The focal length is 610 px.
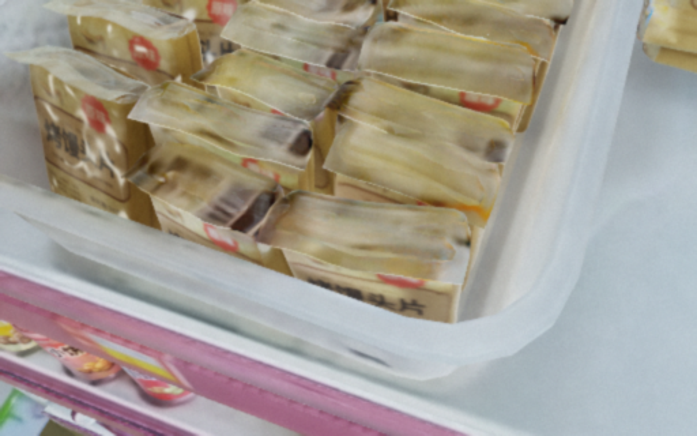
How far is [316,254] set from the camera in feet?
0.544

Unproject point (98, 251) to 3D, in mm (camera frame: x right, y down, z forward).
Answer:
(-89, 12, 218)

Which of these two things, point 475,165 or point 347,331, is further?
point 475,165

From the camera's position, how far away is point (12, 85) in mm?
226

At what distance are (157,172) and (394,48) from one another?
87 millimetres

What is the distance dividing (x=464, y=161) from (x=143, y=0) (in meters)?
0.157

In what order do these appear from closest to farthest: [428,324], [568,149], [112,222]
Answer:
[428,324] < [112,222] < [568,149]

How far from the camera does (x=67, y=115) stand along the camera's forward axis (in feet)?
0.729

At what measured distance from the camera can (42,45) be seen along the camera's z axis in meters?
0.234

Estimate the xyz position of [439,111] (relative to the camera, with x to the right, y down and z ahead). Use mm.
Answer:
(28, -33, 191)

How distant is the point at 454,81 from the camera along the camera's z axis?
199 millimetres

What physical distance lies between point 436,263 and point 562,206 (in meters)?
0.035

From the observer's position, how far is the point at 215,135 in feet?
0.637

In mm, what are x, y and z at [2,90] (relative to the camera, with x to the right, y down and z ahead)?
(-126, -46, 223)

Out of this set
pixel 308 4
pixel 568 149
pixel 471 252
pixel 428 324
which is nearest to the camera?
pixel 428 324

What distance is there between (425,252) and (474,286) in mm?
79

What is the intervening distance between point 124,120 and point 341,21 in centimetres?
8.2

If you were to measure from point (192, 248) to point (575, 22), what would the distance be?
0.780ft

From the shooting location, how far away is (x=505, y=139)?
18.4 cm

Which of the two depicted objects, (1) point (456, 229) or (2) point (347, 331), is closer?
(2) point (347, 331)

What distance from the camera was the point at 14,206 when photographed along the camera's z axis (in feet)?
0.542

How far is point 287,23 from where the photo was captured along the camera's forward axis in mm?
221

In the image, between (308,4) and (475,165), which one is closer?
(475,165)
